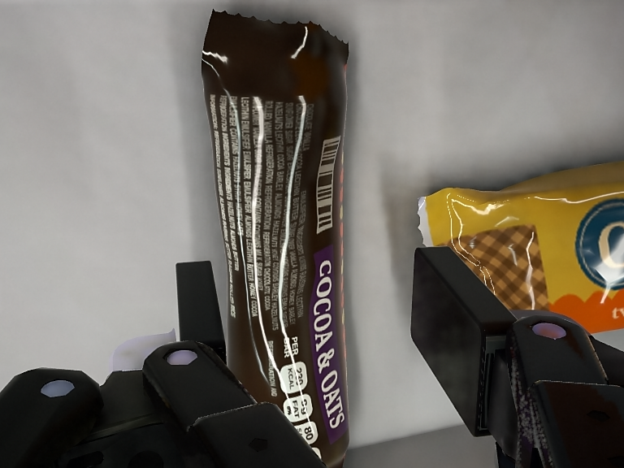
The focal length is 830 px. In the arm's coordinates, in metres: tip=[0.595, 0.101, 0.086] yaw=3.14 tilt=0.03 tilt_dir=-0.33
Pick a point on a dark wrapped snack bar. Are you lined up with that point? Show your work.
Dark wrapped snack bar: pixel (262, 185)
Where the gripper would land: (290, 243)
Error right in the picture ≈ -0.007 m
Error up in the picture ≈ 0.015 m
Picture right, in the arm's axes = (cos(yaw), sin(yaw)) = (cos(3.14), sin(3.14)) = (-1.000, 0.002)
Picture up, in the arm's axes = (-sin(yaw), cos(yaw)) = (-0.002, -1.000)
Move = error right × picture right + error up × picture up = -0.007 × (-1.000, 0.002) + 0.015 × (-0.002, -1.000) = (0.007, -0.015) m
Target = tip + move = (0.595, 0.101) + (0.007, -0.015) = (0.602, 0.086) m
Distance to move = √(0.007² + (-0.015)²) = 0.017 m
Lined up (within 0.02 m)? 0.017 < 0.02, so yes
